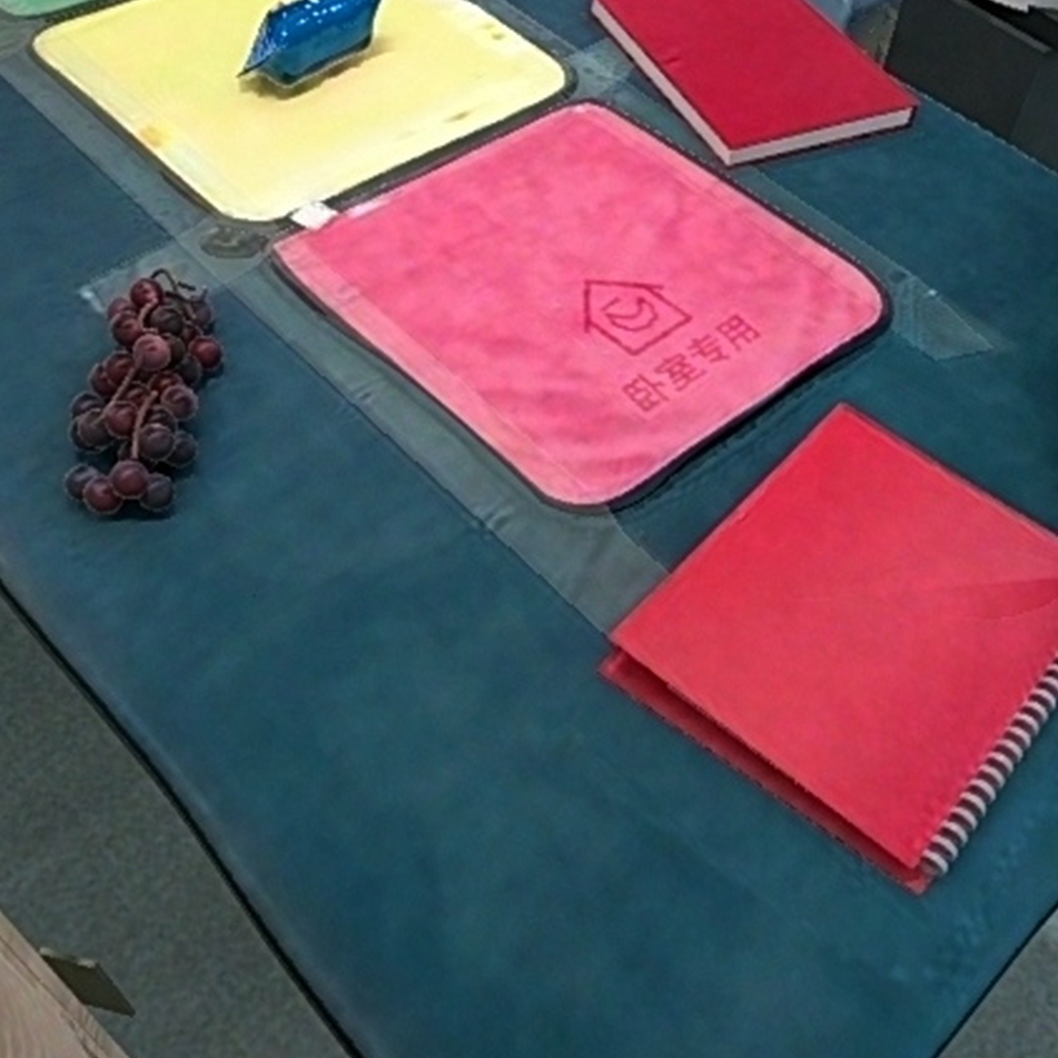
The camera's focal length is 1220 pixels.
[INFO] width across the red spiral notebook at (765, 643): 18.1 centimeters
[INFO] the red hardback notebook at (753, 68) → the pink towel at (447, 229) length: 27.8 centimeters
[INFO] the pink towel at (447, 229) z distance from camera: 77.4 centimeters
